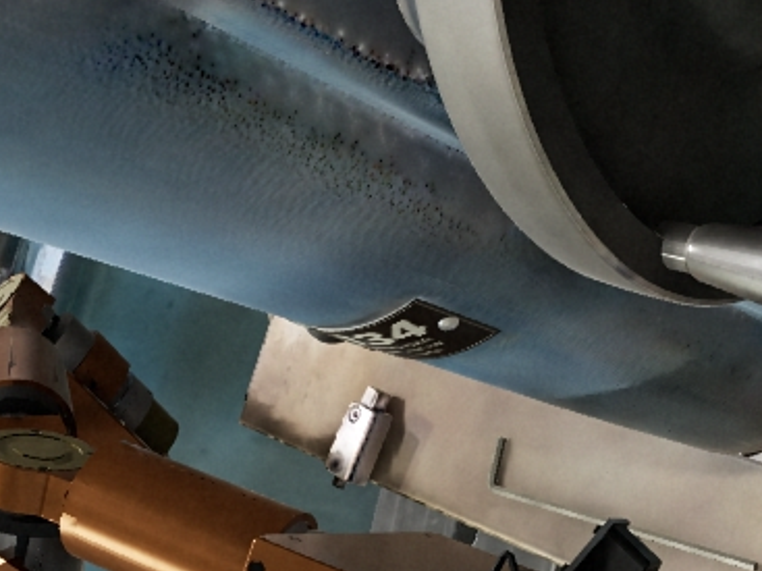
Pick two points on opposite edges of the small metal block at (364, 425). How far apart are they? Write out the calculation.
Real span ≈ 5.7 cm
Endpoints: (340, 487), (379, 388)
Apparent span = √((379 − 340)² + (487 − 388)²) = 106 px
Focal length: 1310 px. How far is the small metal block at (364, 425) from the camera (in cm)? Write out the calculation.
Distance = focal length × real span / apparent span = 1310 × 5.7 / 106 = 70.4 cm
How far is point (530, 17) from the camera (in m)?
0.212
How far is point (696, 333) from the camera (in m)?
0.384
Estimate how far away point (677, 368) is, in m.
0.388
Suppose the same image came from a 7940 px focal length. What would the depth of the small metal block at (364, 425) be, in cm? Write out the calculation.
Distance = focal length × real span / apparent span = 7940 × 5.7 / 106 = 427.0 cm
